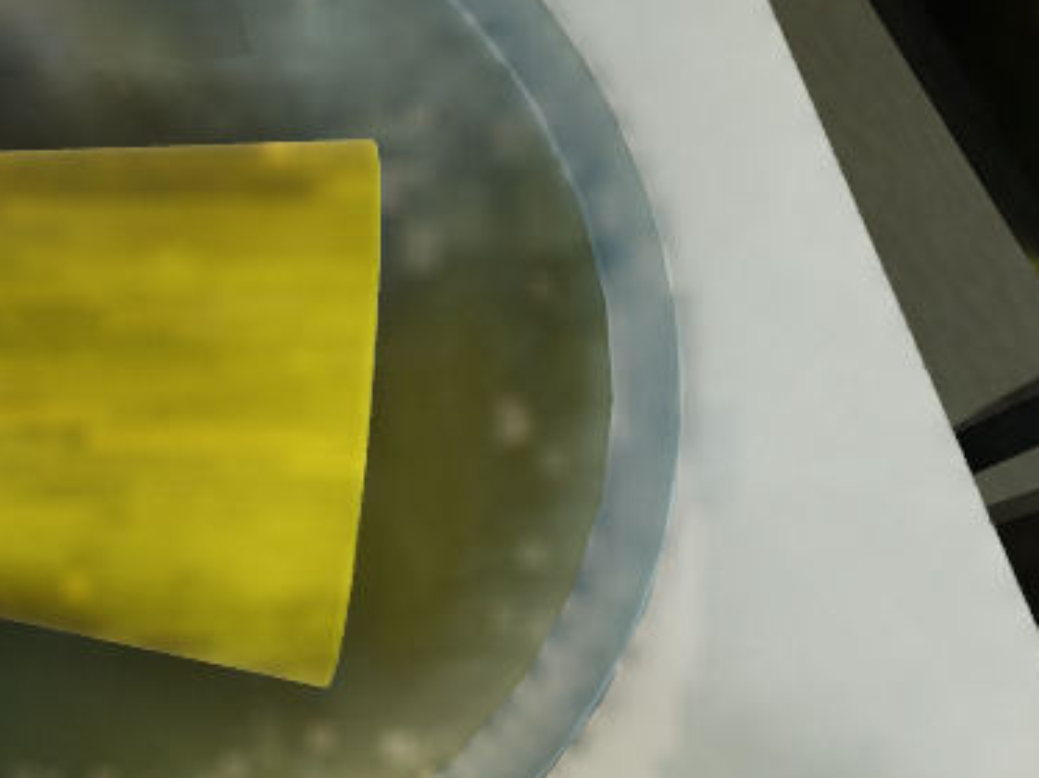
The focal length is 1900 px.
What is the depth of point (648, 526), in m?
0.265
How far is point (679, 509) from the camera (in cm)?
26.9
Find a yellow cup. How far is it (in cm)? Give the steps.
Location: (37, 332)
Edge pixels: (19, 622), (50, 150)
Apparent span = √((50 - 19)² + (622 - 150)²) = 473 px
Actual span ≈ 6.2 cm
Distance from the camera = focal length × actual span / apparent span = 1900 × 6.2 / 473 = 24.9 cm
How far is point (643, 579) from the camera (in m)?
0.264
